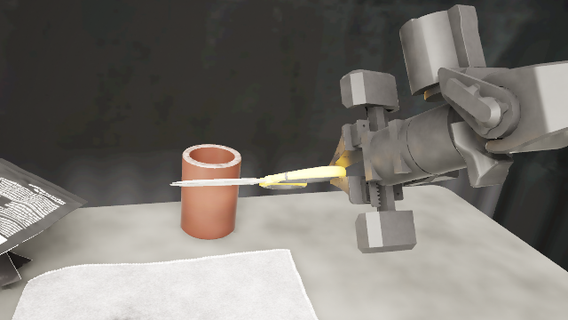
The yellow handled scissors at pixel x=335, y=172 and pixel x=202, y=308: distance? Reply in plain English.
Roughly 21.4 cm in a straight line.
Tell me if pixel x=253, y=254 is nearer to the camera than 40 cm.
no
i need the depth for the yellow handled scissors at pixel x=335, y=172
Reply in plain English.
It's roughly 51.3 cm from the lens.
which is nearer, pixel x=461, y=37 or the flat packet at pixel x=16, y=258
Reply in plain English.
Going with pixel x=461, y=37.
Between pixel x=211, y=157 and pixel x=366, y=296, which is at greater depth? Reply in plain English.
I think pixel x=211, y=157.
Please compute the straight-line distance between pixel x=207, y=182 and pixel x=461, y=37. Reply in plain English.
It comes to 29.1 cm.
For this image, determine the depth of pixel x=311, y=294. Reply in plain English.
The depth is 56.1 cm.
Tell me the distance between the flat packet at pixel x=16, y=258 and pixel x=253, y=254. Reply in plain English.
About 29.1 cm apart.
